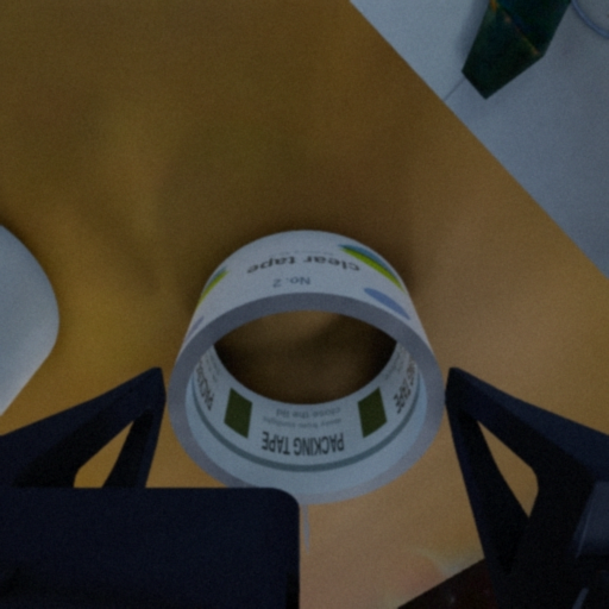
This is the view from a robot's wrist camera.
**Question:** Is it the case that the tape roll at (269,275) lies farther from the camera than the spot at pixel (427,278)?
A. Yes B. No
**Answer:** B

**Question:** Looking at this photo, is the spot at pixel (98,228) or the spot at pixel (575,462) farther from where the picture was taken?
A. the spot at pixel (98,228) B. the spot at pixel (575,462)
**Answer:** A

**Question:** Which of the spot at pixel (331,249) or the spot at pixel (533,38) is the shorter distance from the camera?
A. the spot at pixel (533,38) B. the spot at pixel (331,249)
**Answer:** B

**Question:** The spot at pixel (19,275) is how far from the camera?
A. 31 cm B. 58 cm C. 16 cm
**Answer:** C

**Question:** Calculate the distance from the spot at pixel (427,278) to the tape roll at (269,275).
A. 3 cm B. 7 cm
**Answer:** B

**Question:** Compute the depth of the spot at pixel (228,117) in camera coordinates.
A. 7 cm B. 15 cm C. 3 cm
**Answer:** B

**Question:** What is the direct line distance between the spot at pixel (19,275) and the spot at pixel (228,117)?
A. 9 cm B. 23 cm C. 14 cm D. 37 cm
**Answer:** A

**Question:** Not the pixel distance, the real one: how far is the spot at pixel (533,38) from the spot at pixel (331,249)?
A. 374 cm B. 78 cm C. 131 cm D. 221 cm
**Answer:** B

